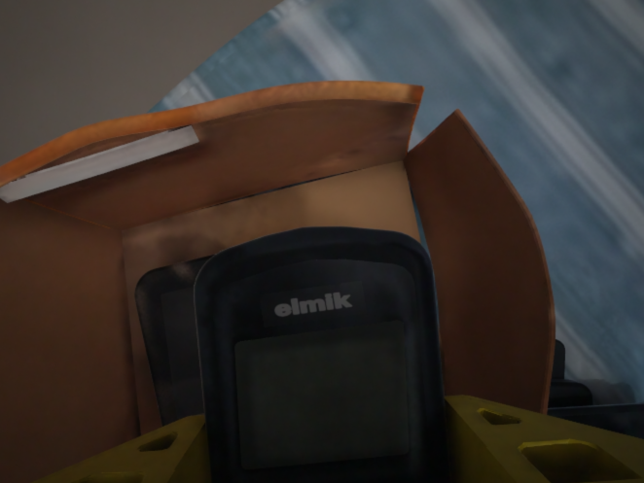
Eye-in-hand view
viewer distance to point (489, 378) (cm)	17.9
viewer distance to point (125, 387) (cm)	20.5
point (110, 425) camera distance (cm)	19.4
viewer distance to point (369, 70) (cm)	23.7
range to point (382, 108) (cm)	15.9
